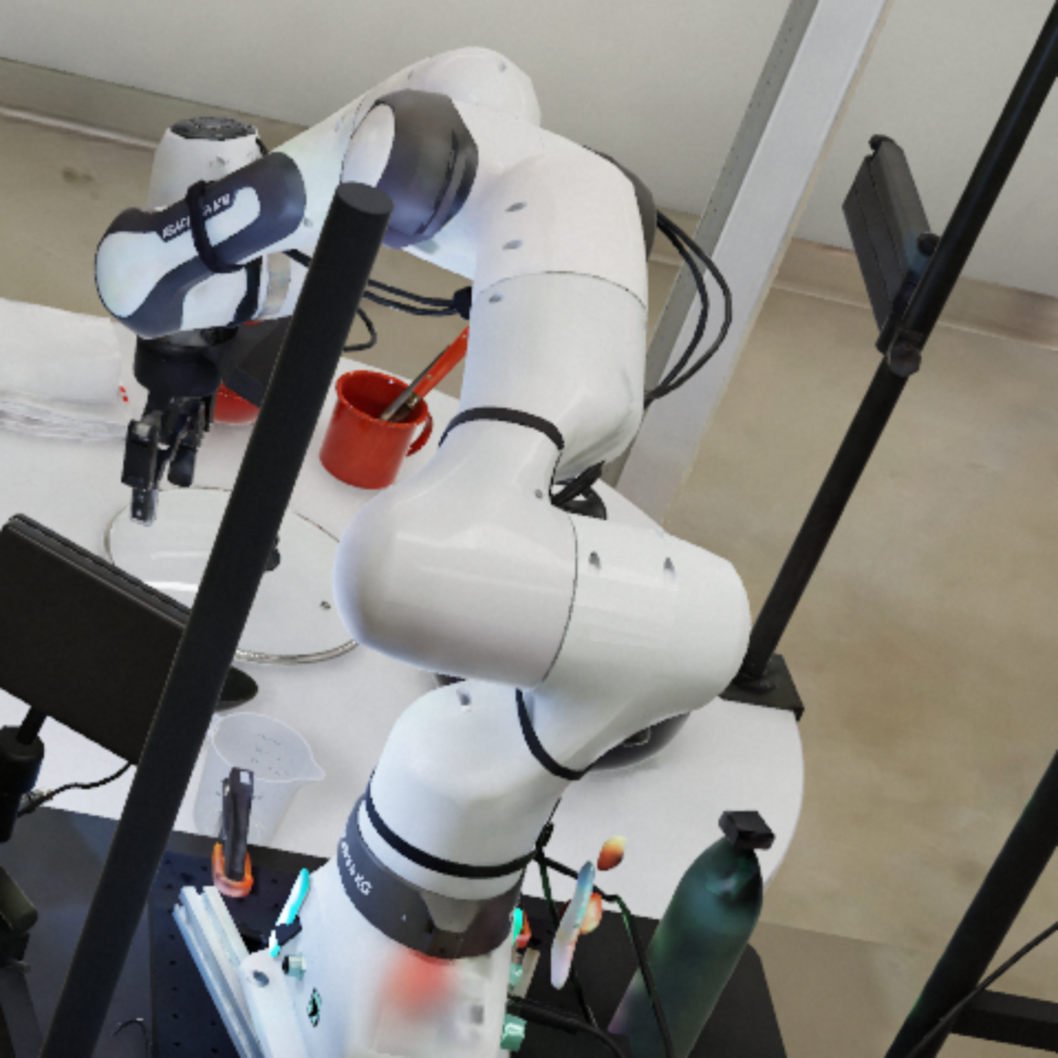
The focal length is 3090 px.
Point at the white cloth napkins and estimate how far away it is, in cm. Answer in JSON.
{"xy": [54, 419], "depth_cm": 282.4}
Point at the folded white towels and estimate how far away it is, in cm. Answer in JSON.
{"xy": [69, 353], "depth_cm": 286.3}
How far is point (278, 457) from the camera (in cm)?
149.9
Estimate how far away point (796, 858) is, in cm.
387.9
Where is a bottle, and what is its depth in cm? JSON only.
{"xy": [710, 887], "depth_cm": 204.0}
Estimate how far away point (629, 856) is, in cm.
255.6
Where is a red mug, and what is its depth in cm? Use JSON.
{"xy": [355, 444], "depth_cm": 287.7}
